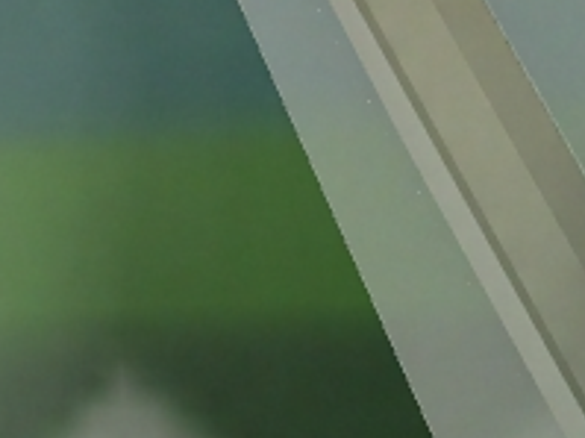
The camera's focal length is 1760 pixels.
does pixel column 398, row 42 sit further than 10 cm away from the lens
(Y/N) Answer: N
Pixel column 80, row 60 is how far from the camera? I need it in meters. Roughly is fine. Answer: About 0.05 m from the camera.
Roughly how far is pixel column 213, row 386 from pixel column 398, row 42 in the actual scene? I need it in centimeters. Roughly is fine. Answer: approx 1 cm
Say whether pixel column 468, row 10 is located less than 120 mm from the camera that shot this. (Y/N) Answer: Y
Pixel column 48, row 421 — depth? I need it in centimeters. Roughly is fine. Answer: Roughly 5 cm from the viewpoint.
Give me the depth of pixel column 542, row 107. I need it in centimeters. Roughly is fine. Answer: It's 5 cm away.
